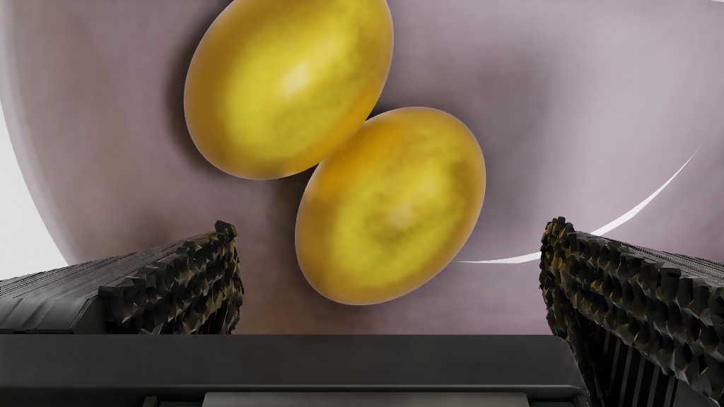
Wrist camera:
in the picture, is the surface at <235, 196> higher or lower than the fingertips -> Higher
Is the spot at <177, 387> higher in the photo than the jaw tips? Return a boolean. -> False
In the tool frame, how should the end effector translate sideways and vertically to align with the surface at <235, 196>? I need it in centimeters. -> Left 4.3 centimeters / down 1.5 centimeters
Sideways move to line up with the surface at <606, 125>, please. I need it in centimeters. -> Right 6.4 centimeters
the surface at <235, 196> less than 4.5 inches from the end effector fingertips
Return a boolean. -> True
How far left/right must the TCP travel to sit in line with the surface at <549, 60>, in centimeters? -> Right 4.6 centimeters
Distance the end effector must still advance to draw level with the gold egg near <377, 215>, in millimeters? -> Approximately 29 millimeters
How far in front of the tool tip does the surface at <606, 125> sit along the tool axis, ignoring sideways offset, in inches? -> Approximately 2.8 inches
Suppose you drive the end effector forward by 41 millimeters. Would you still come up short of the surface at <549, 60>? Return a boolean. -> True
